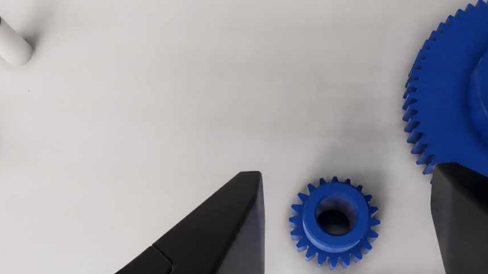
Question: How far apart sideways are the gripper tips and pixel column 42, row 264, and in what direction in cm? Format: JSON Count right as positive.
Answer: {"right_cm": -7.5}

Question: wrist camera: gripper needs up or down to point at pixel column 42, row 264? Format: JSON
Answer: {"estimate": "down"}

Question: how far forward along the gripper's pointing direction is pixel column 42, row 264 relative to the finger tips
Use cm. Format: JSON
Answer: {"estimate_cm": 2.7}

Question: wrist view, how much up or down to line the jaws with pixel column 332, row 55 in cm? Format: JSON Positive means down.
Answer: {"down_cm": -0.8}

